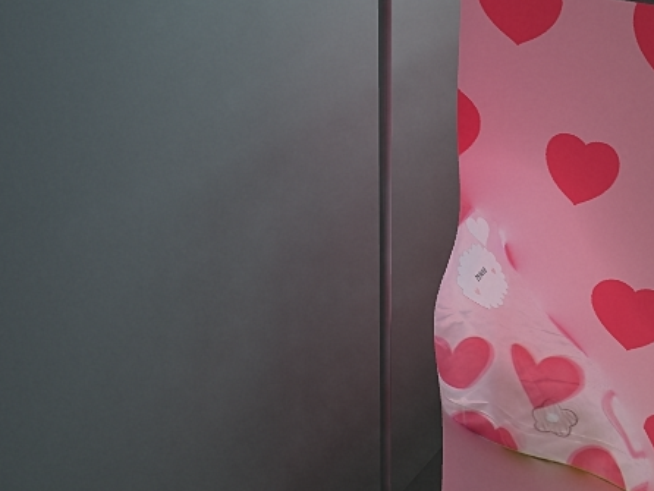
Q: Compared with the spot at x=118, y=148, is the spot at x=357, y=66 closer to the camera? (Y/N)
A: N
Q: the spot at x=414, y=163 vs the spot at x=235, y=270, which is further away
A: spot at x=414, y=163
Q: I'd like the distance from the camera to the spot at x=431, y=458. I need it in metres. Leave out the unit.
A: 3.24
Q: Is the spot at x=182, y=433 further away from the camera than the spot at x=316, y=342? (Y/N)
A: N
